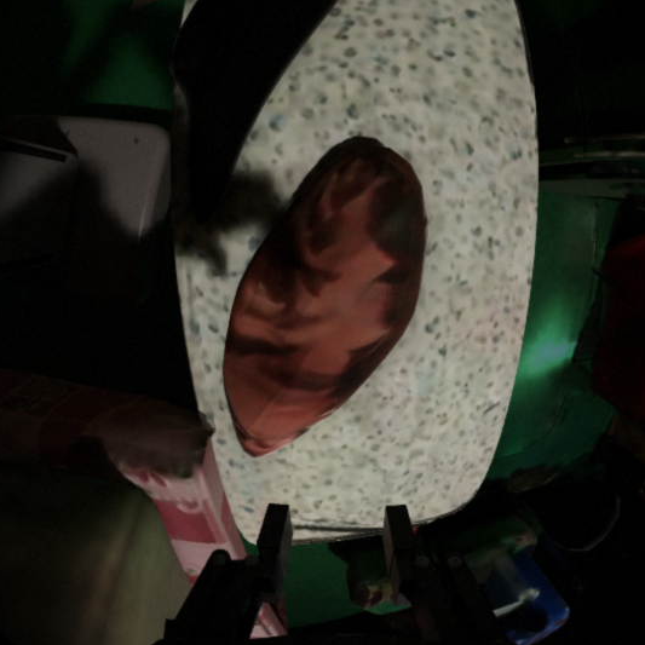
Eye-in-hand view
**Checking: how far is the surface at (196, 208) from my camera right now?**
19.5 centimeters, roughly.

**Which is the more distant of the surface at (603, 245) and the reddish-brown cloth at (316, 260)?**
I think the surface at (603, 245).

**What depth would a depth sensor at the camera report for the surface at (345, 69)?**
19.0 centimeters or so.

